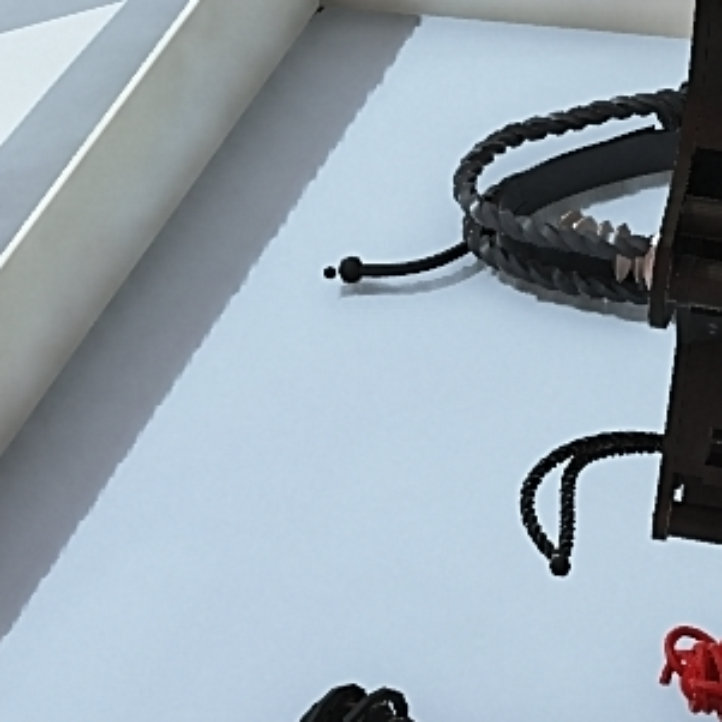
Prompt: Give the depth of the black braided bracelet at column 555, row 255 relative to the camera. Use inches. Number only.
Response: 44.3

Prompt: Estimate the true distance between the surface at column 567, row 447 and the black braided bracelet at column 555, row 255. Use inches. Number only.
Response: 7.8

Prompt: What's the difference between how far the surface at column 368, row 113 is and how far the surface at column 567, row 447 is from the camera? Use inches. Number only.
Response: 10.3

